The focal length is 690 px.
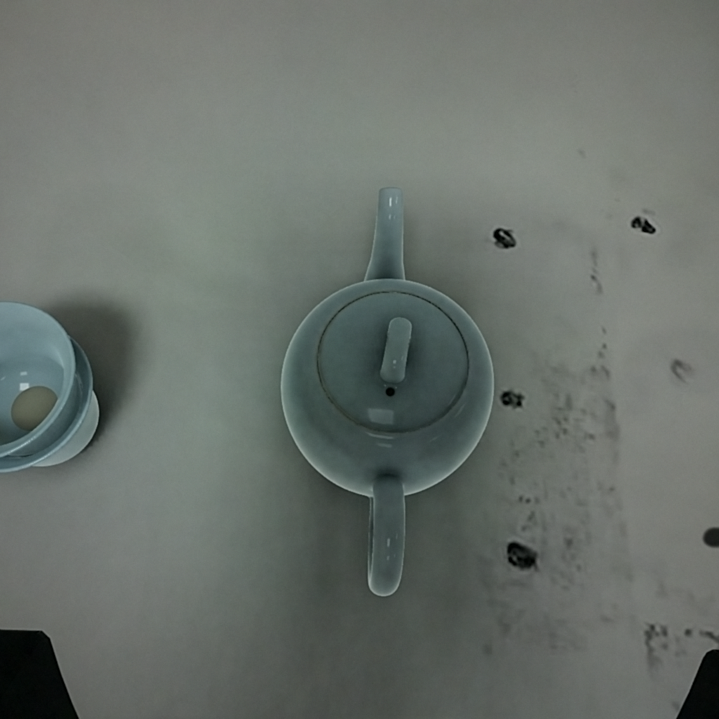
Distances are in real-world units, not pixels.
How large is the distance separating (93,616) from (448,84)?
0.292 metres

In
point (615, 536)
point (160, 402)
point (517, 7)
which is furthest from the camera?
point (517, 7)

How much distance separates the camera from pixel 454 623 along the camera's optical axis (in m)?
0.253

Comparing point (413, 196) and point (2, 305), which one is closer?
point (2, 305)

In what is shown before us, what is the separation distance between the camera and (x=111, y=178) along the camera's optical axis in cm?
33.0

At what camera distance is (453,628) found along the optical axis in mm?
253

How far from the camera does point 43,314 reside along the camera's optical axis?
0.771ft

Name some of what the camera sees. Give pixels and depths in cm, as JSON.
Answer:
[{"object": "pale blue teaware", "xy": [373, 353], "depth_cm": 20.7}, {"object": "pale blue porcelain teapot", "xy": [347, 460], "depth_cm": 20.8}]

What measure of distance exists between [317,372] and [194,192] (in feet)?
0.521

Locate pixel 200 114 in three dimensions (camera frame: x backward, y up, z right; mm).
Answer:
(-345, 123, -80)

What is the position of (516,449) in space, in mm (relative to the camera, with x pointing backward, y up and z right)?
(-278, -36, 63)

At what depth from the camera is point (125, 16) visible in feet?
1.215

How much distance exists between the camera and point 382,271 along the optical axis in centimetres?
24.8

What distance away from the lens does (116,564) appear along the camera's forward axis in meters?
0.262

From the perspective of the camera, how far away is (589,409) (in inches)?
11.20

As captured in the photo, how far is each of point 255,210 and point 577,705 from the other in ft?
0.797

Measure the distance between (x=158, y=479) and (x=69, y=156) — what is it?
17.0cm

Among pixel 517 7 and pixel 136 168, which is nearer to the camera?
pixel 136 168
